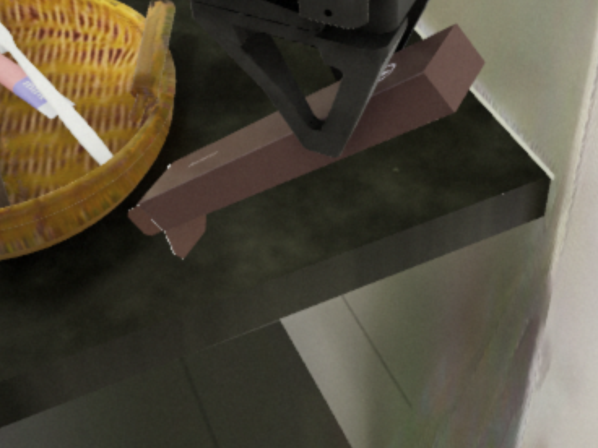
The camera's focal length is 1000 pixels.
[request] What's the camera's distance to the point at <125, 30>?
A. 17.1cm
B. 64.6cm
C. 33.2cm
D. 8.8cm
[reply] B. 64.6cm
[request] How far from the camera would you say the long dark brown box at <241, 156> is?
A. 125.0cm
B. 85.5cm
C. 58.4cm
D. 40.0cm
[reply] D. 40.0cm
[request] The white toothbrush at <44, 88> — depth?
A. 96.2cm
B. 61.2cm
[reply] B. 61.2cm
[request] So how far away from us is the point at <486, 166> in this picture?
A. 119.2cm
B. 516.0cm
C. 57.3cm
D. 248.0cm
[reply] C. 57.3cm
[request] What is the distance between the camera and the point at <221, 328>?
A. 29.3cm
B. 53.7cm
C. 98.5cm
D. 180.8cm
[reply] B. 53.7cm
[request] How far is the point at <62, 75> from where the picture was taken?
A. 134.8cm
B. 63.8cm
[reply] B. 63.8cm
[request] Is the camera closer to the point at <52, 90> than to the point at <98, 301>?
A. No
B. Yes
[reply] A. No
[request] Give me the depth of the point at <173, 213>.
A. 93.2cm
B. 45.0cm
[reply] B. 45.0cm
